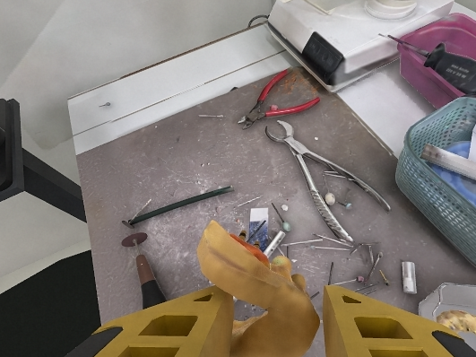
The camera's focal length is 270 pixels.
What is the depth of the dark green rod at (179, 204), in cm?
32.9
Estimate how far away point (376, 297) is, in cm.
27.1
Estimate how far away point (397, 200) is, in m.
0.322
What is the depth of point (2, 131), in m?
0.411
